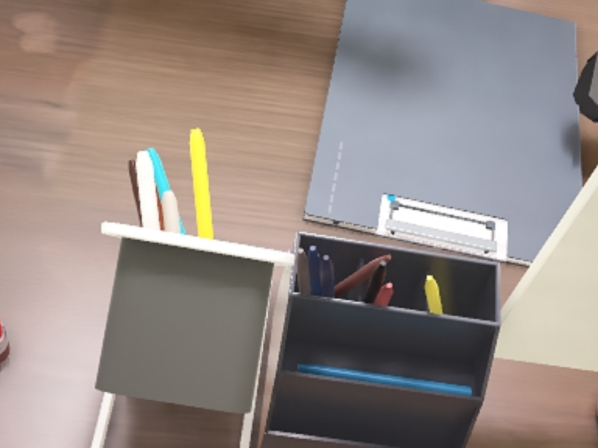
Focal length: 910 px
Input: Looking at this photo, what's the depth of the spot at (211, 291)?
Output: ~48 cm
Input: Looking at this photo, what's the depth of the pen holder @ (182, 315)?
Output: ~48 cm
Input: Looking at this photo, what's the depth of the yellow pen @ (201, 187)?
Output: ~54 cm
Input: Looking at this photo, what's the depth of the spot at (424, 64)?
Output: ~88 cm
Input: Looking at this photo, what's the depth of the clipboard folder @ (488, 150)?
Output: ~82 cm
